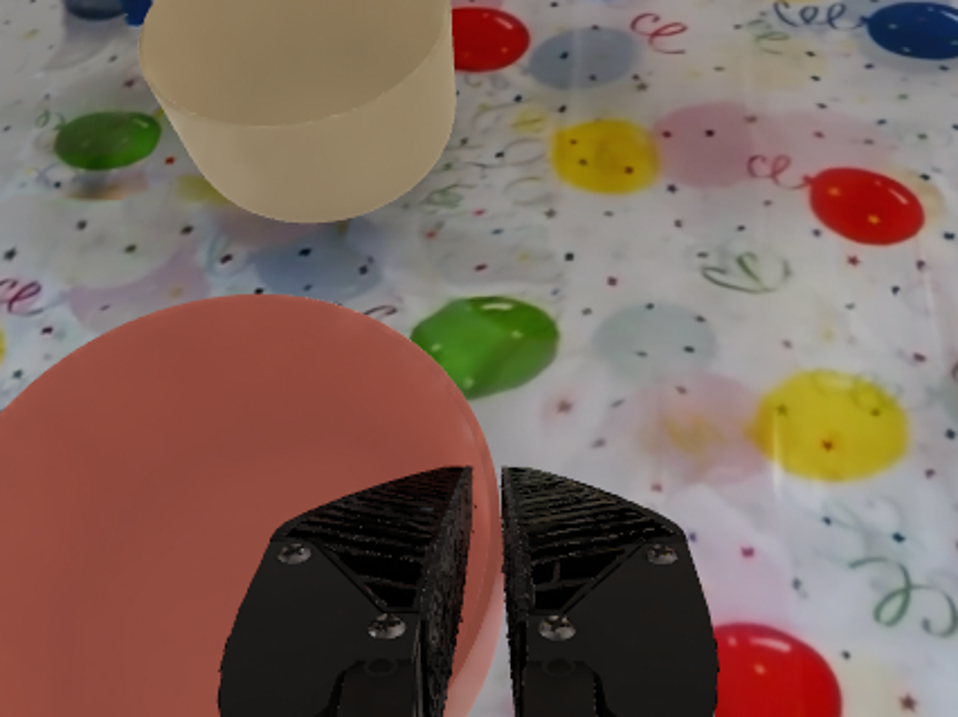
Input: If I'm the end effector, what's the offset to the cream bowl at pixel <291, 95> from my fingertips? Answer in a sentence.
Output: I'd say 8.5 cm to the left, 7.5 cm up and 22.1 cm forward.
